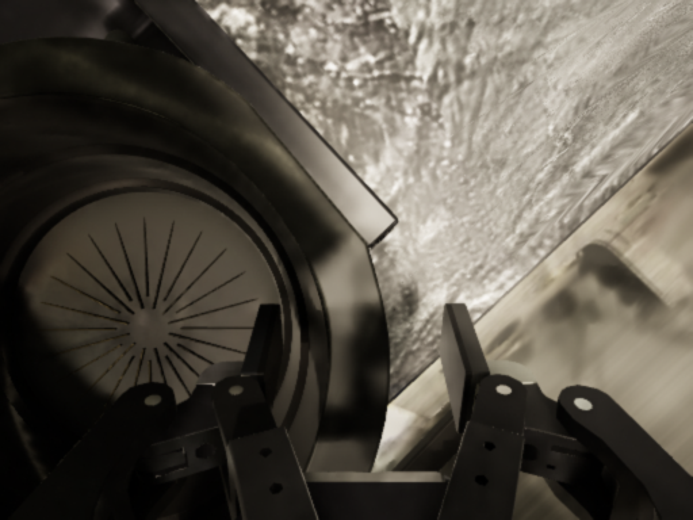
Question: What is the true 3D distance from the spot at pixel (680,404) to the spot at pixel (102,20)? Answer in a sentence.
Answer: I get 127.7 centimetres.

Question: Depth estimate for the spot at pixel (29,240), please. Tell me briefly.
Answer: About 20.8 centimetres.

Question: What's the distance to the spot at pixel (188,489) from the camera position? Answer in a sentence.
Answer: That's 19.8 centimetres.

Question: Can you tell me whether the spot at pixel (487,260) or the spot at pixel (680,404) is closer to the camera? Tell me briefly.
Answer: The spot at pixel (487,260), by the look of it.

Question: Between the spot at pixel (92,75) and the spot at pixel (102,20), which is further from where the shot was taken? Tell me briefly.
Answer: Looks like the spot at pixel (102,20).

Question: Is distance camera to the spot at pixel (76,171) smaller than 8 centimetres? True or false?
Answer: false

